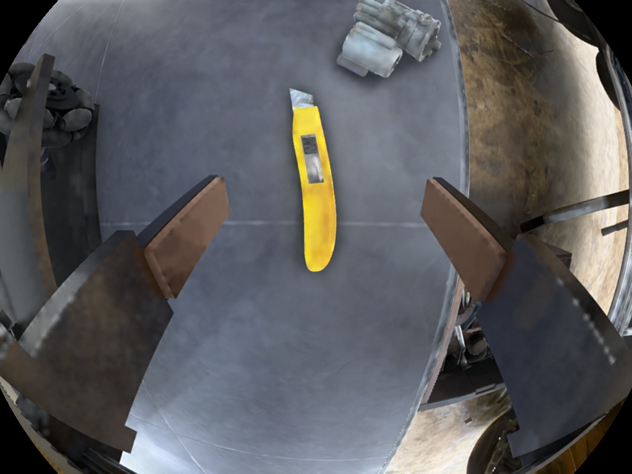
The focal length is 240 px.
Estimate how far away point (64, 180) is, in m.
0.175
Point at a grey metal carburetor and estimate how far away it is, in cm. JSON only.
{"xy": [375, 28], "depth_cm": 13.0}
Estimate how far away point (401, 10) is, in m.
0.114
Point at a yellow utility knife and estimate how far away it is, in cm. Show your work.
Pixel: (308, 121)
Edge pixels: (300, 180), (331, 177)
Apparent size = √((331 − 300)² + (180 − 177)²) = 31 px
True size ≈ 2.3 cm
Distance from the camera = focal length × true size ÷ apparent size = 240 × 2.3 ÷ 31 = 17.8 cm
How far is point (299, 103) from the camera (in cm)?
16.7
